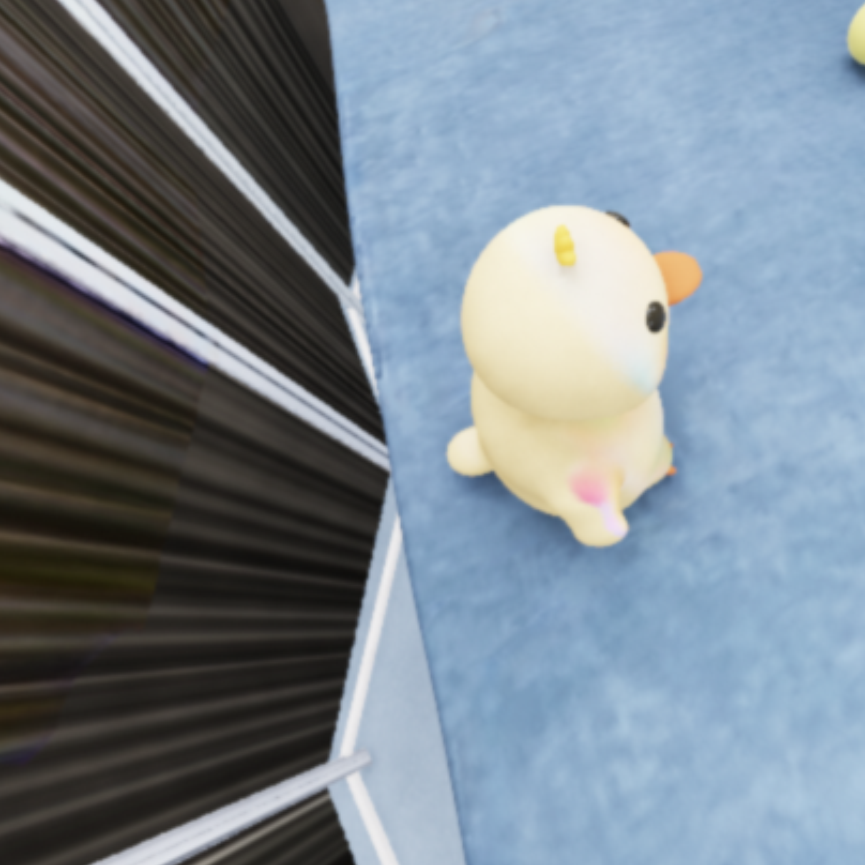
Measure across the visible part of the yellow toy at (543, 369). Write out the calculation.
True size ≈ 7.9 cm
Endpoints: (469, 360), (657, 385)
Apparent size = sqrt((657 - 469)^2 + (385 - 360)^2) = 190 px
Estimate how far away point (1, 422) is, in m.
0.418
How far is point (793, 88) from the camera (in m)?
0.437
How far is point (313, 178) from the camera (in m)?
1.192
